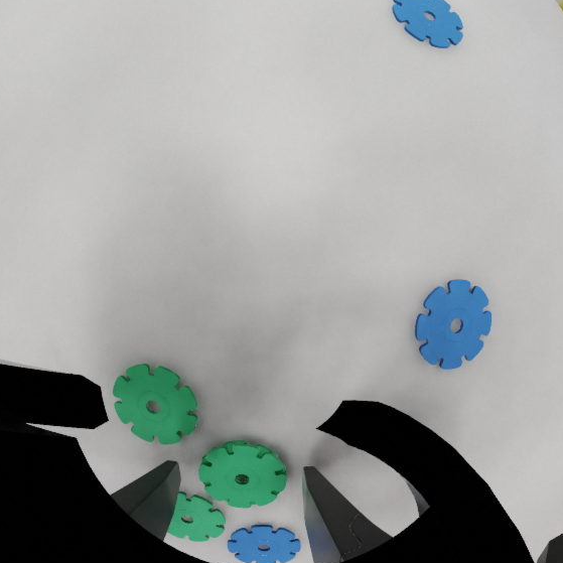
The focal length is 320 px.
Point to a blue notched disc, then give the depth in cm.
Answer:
(463, 338), 10.5 cm

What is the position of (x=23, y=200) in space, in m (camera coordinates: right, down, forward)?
(-0.103, -0.031, 0.098)

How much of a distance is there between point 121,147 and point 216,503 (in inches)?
5.65

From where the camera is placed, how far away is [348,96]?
0.10 metres

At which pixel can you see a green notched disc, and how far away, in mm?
(206, 524), 111 mm

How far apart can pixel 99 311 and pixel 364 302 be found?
9.2 cm

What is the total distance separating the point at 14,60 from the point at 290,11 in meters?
0.13

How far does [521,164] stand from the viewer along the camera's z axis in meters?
0.10

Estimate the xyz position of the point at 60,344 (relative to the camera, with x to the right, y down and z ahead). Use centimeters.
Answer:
(-8.5, 2.6, 10.4)

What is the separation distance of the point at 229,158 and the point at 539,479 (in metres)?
0.23

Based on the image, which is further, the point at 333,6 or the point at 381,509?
the point at 381,509

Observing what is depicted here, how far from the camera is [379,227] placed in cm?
10.3

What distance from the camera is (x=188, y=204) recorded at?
0.10 metres

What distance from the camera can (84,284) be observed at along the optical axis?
102mm

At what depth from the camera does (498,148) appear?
0.330 ft

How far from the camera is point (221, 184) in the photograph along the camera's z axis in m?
0.10

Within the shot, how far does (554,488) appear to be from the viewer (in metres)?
0.12
